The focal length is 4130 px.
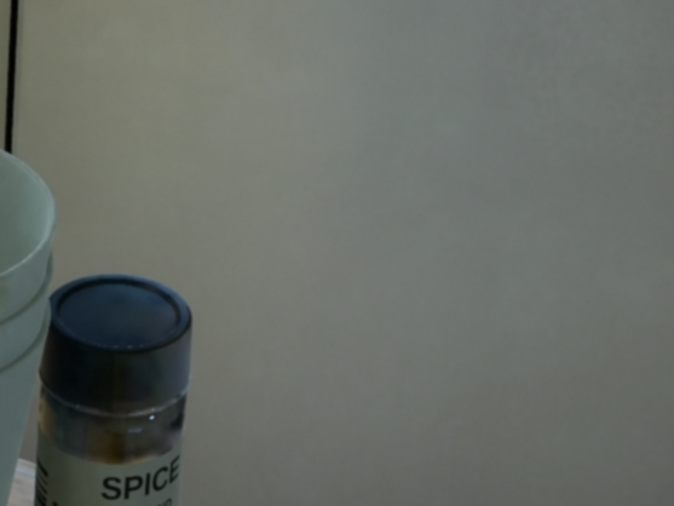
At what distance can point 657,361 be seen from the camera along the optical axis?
226.5cm

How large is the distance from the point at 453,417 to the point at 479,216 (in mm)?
135

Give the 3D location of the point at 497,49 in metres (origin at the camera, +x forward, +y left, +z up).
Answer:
(2.212, -0.086, 0.109)

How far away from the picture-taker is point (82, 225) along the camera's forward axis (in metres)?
2.386

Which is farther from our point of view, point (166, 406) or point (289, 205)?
point (289, 205)

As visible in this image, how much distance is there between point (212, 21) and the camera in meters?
2.281

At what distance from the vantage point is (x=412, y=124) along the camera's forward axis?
2.258m

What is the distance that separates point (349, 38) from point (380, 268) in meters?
0.142

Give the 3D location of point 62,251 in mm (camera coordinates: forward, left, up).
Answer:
(2401, 160, 1)

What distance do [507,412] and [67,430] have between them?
3.681 ft

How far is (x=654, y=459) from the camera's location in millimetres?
2297

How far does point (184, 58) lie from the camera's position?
2300 mm

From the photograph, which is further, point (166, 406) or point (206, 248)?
point (206, 248)

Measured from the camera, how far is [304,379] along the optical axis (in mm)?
2372

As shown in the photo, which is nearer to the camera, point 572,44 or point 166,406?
point 166,406

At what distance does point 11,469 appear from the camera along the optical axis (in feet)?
3.867

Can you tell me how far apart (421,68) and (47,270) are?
43.13 inches

